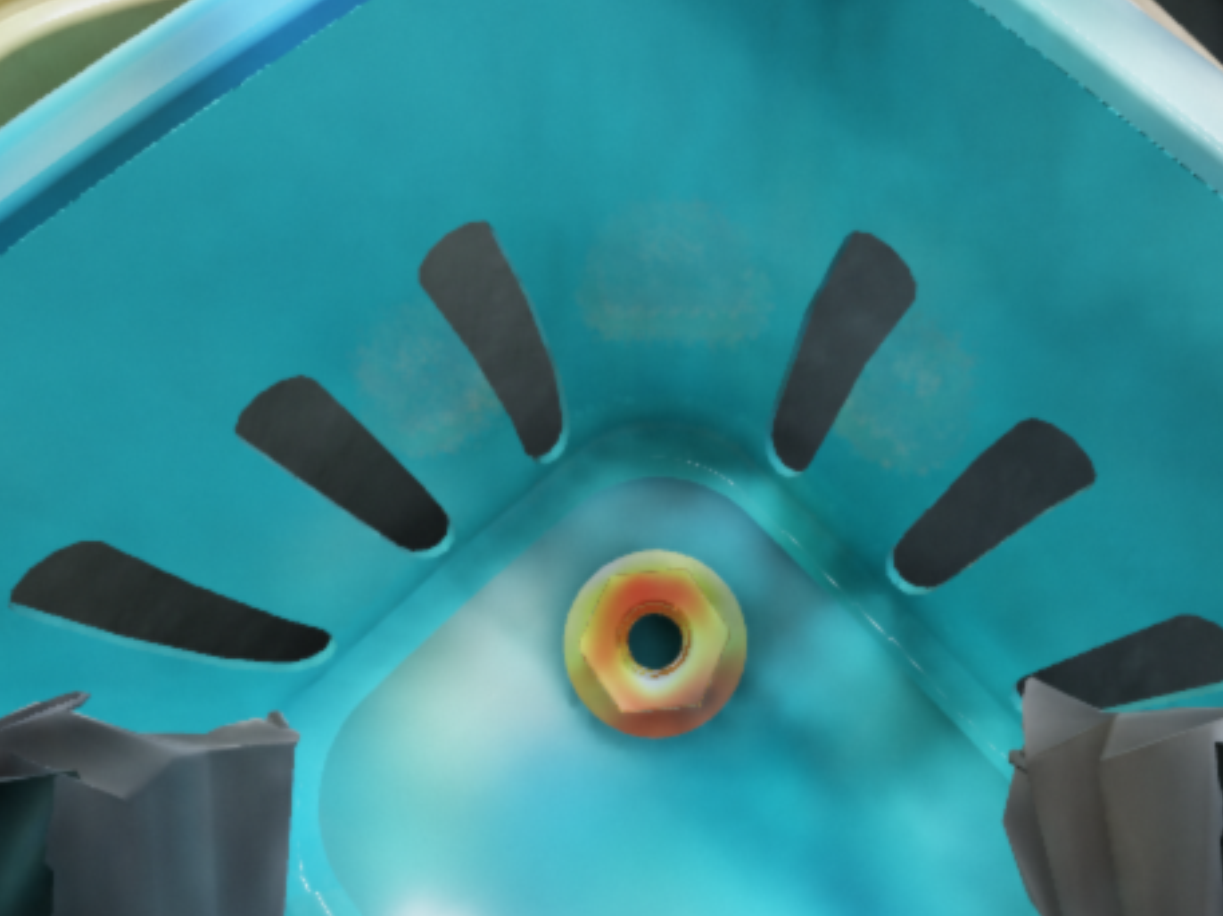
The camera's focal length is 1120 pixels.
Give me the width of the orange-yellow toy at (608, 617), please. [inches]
roughly 1.3 inches
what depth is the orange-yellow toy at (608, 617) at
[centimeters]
roughly 20.0 centimeters
